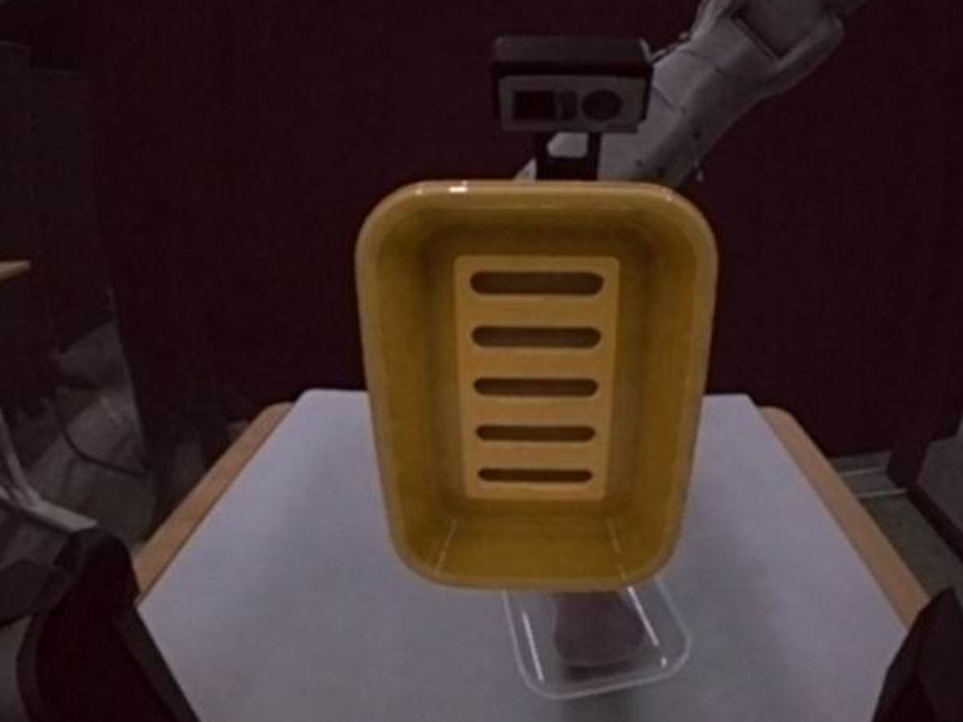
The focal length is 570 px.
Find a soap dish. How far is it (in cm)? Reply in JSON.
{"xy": [522, 454], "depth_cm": 18.0}
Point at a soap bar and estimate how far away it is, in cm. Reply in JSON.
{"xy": [600, 629], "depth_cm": 26.1}
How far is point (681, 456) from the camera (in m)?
0.152
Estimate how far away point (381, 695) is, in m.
0.241
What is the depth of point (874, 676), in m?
0.229
